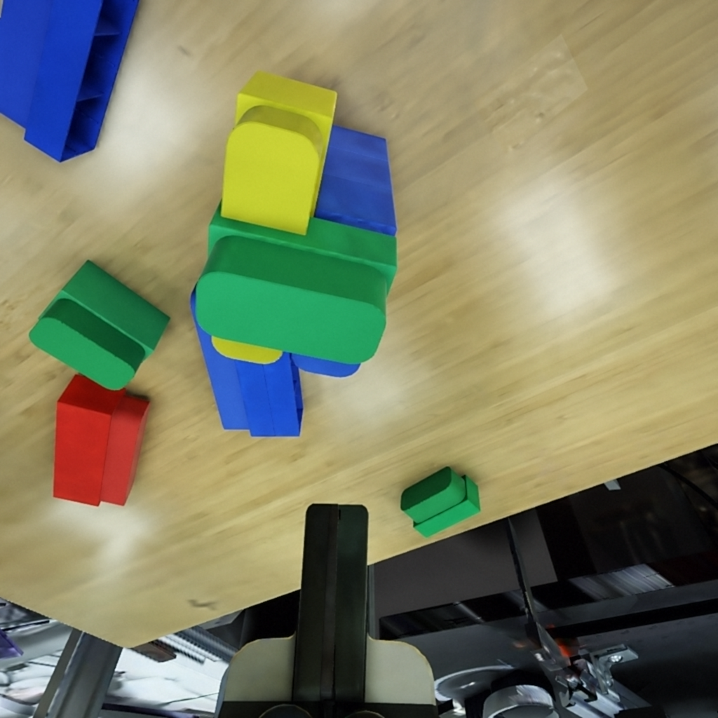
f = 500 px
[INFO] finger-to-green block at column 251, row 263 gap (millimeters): 83
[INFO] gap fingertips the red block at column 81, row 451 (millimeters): 352
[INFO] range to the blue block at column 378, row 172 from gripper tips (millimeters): 169
